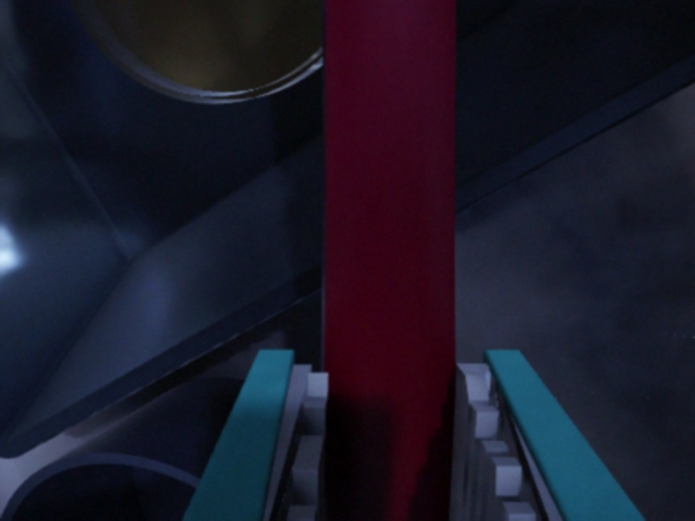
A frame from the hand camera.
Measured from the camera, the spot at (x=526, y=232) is 0.165 meters away.
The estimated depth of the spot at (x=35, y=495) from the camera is 0.168 meters.
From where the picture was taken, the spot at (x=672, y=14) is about 0.106 meters away.
